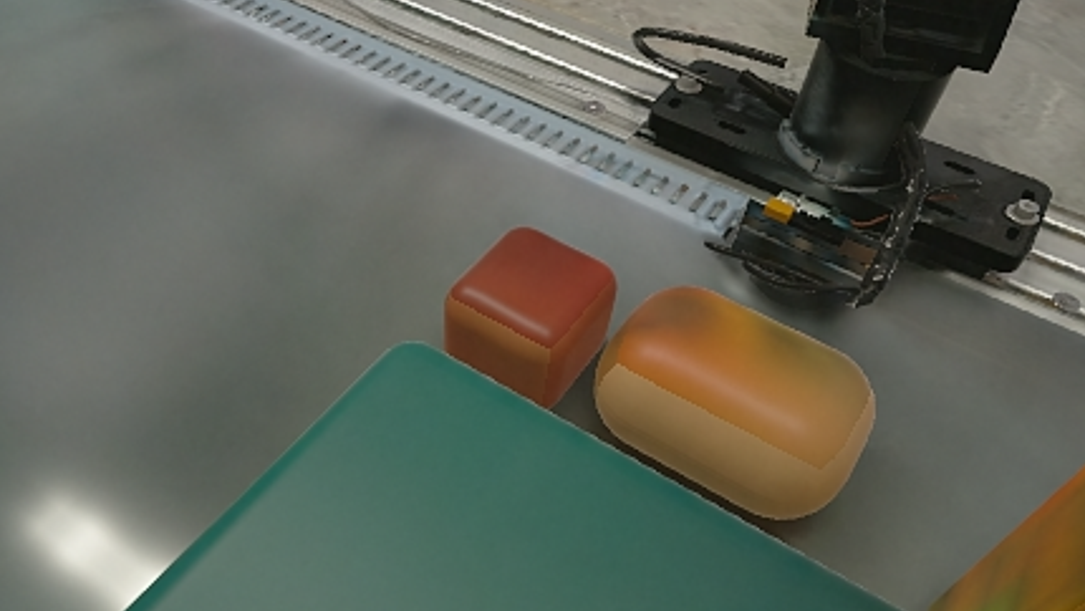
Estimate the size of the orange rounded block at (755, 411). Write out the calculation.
Actual size ≈ 9.5 cm
Edge pixels: (610, 339), (854, 461)
Size in the image = √((854 - 610)² + (461 - 339)²) = 273 px
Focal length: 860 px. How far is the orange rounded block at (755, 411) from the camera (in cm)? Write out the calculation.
Distance from the camera = focal length · actual size / size in the image = 860 · 9.5 / 273 = 29.9 cm
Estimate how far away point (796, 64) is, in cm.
53.2
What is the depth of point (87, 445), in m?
0.336
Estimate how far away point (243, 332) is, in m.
0.376
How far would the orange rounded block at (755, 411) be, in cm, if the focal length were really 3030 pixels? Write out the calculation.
Distance from the camera = focal length · actual size / size in the image = 3030 · 9.5 / 273 = 105.4 cm
